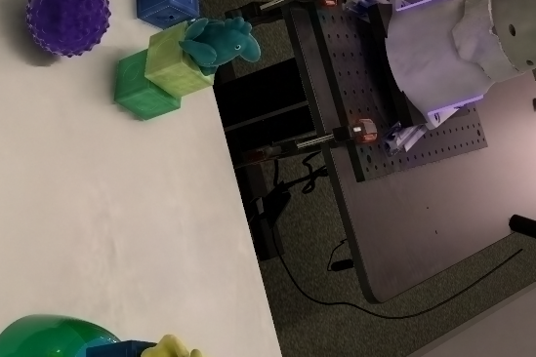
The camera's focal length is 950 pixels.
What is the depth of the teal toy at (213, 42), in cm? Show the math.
Real size ≈ 6.8 cm
Edge pixels: (186, 51), (249, 32)
Size in the image = √((249 - 186)² + (51 - 32)²) = 66 px
Depth = focal length × real size / size in the image = 950 × 6.8 / 66 = 97.9 cm
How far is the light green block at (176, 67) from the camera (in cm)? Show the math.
Real size ≈ 7.5 cm
Edge pixels: (160, 31), (188, 94)
Size in the image = √((188 - 160)² + (94 - 31)²) = 69 px
Depth = focal length × real size / size in the image = 950 × 7.5 / 69 = 103.3 cm
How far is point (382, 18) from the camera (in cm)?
126.2
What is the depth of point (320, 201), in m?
2.560
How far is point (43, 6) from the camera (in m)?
0.928
